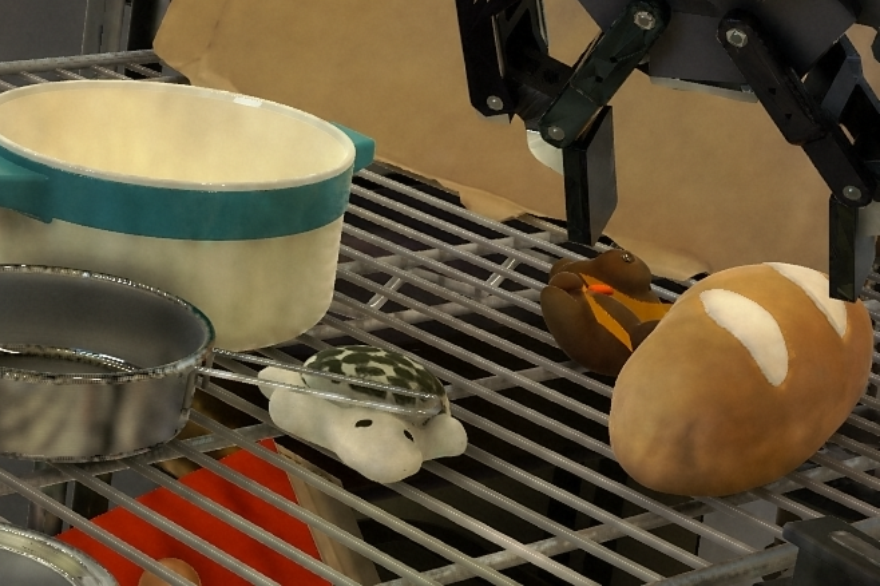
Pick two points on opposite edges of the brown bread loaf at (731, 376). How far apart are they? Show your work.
Physical size: about 6.1 cm
Opposite edges: (662, 319), (819, 449)
Size in pixels = sqrt((819 - 662)^2 + (449 - 319)^2) = 204 px
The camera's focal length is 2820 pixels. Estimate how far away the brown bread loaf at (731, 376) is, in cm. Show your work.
Depth = focal length * physical size / size in pixels = 2820 * 6.1 / 204 = 84.3 cm
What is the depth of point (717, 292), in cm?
86.2
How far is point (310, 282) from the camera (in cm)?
91.5
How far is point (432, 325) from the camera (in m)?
1.74
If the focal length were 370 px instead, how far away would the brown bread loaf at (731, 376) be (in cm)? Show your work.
Depth = focal length * physical size / size in pixels = 370 * 6.1 / 204 = 11.1 cm
